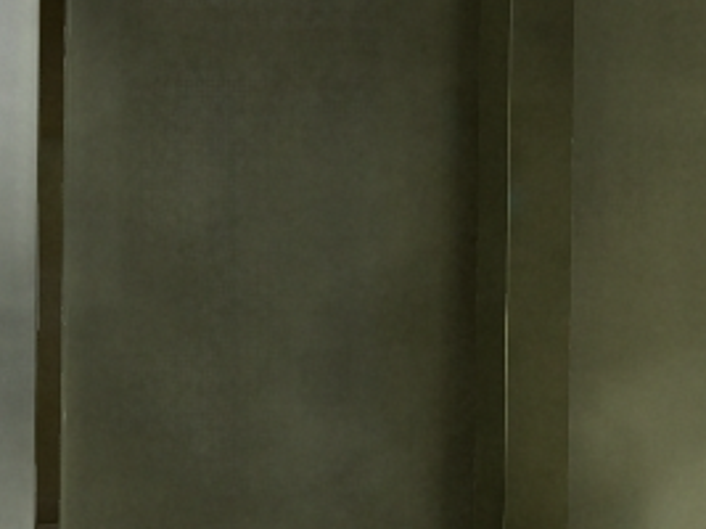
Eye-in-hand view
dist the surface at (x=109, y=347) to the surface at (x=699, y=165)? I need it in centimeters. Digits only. 13.9
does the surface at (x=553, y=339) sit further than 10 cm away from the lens yes
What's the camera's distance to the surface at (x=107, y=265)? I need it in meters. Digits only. 0.147
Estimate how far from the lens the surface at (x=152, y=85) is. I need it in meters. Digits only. 0.153
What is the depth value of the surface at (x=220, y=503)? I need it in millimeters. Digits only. 148
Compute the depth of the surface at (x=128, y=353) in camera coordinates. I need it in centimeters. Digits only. 14.7
